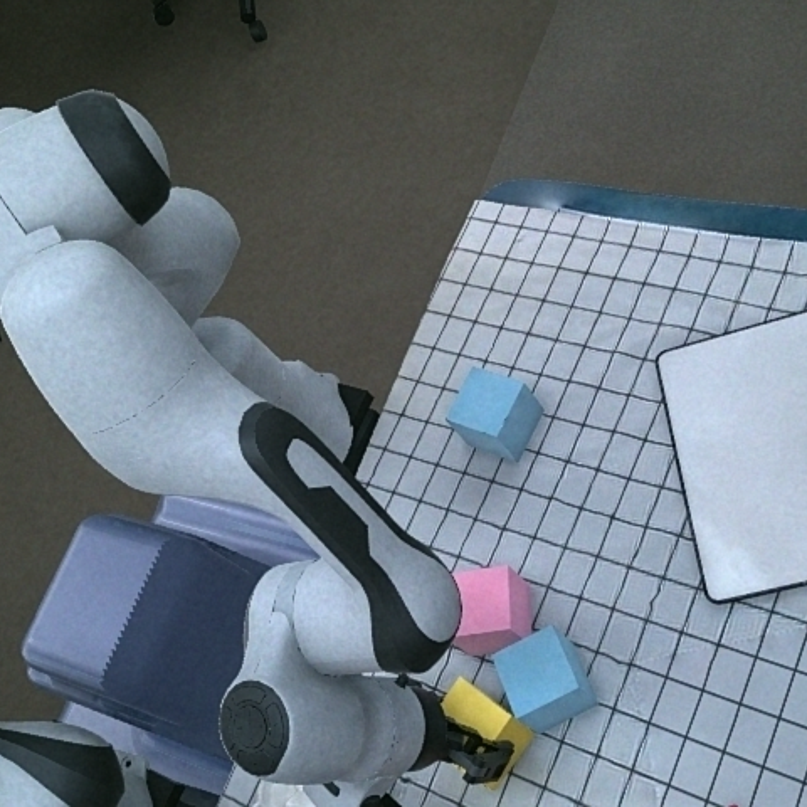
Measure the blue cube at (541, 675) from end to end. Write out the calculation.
Physical size ≈ 9.4 cm
Endpoints: (523, 639), (564, 720)
Size in the image = sqrt((564 - 523)^2 + (720 - 639)^2) = 91 px
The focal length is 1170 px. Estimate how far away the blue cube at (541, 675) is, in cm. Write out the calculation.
Depth = focal length * physical size / size in the image = 1170 * 9.4 / 91 = 120.9 cm
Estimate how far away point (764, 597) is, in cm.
115.6
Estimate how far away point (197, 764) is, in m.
1.71
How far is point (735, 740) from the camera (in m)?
1.10
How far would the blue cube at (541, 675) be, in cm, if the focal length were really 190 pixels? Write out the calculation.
Depth = focal length * physical size / size in the image = 190 * 9.4 / 91 = 19.6 cm
